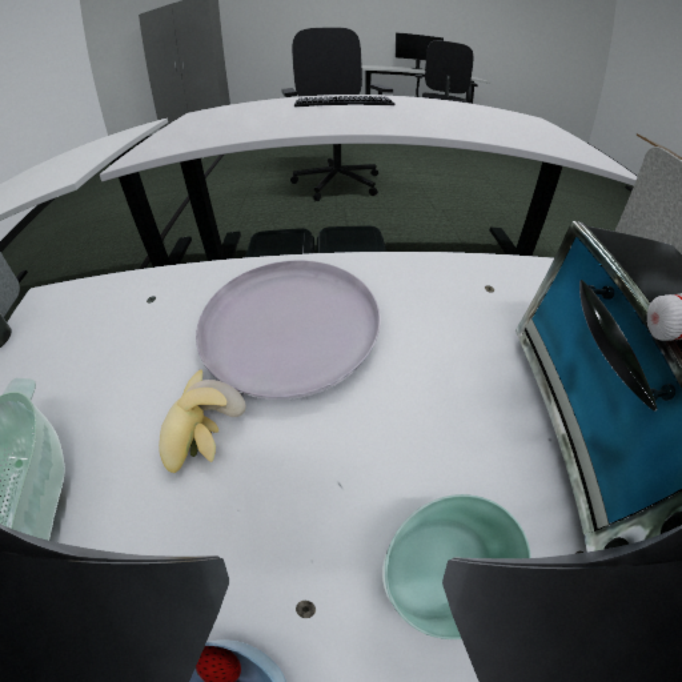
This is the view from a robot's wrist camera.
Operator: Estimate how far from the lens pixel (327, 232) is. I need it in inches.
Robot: 57.2
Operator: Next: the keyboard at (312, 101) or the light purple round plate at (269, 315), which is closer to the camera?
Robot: light purple round plate
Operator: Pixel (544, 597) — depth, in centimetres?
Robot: 3.6
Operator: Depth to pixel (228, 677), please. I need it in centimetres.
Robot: 17.3
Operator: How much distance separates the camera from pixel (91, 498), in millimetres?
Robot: 308
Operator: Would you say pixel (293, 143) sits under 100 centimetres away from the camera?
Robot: Yes.
